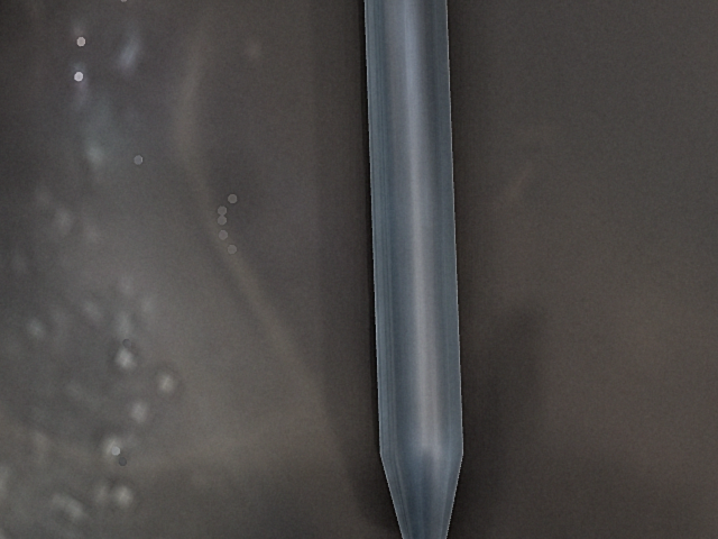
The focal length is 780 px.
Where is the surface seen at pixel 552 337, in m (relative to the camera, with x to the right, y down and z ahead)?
(0.036, 0.012, 0.145)

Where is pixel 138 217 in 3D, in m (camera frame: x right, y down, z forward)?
(-0.045, -0.011, 0.159)

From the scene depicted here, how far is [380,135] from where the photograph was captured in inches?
5.38

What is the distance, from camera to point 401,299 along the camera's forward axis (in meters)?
0.134

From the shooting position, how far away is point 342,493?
0.495 ft

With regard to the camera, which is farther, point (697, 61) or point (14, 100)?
point (14, 100)

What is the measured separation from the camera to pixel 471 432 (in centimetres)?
14.7

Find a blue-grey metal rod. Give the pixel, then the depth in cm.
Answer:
(416, 245), 13.4 cm

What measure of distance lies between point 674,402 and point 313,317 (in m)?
0.068

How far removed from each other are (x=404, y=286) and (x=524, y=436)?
38 mm

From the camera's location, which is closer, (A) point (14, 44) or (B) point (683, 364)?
(B) point (683, 364)

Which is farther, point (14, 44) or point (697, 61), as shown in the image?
point (14, 44)

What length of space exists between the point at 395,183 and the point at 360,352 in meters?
0.035

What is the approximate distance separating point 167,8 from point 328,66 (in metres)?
0.036

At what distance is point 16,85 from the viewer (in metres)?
0.164

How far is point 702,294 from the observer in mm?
140

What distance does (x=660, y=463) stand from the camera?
141 millimetres

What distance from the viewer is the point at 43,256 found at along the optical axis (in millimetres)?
162
